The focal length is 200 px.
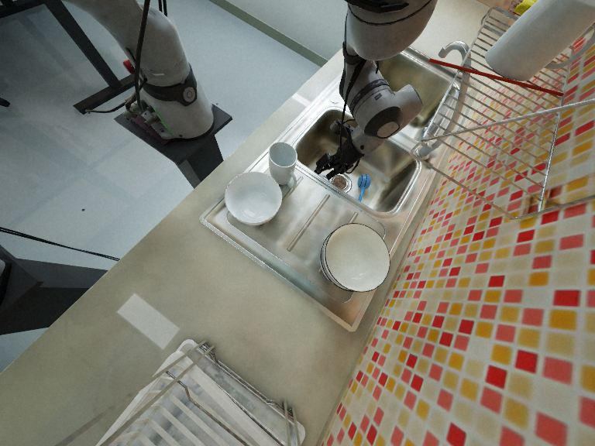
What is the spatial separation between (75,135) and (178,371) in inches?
75.03

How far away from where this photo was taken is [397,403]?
0.302 m

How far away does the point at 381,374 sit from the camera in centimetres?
36.7

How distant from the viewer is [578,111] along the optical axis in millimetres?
335

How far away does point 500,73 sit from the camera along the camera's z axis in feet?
1.230

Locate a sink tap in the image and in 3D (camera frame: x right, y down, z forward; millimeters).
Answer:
(452,46), at (396, -451, 502)

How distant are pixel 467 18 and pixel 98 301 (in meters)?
1.996

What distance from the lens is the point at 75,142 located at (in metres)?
1.381

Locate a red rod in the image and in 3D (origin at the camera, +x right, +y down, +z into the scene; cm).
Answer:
(539, 89), at (45.8, -25.3, 37.1)

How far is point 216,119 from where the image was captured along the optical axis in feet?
1.994

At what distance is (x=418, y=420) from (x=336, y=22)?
93.33 inches

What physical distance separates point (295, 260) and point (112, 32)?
56.5 centimetres

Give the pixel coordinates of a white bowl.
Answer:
(360, 252)

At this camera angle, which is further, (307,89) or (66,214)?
(66,214)

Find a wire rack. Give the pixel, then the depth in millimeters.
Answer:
[517, 118], 216 millimeters

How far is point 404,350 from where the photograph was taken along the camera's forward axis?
0.353 m

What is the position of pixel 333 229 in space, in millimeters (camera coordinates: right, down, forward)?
(104, 19, 567)

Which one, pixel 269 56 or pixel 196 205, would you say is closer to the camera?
pixel 196 205

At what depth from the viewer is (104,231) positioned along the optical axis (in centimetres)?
121.5

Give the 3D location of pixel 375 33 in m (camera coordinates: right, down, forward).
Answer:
(0.099, -0.241, 0.249)
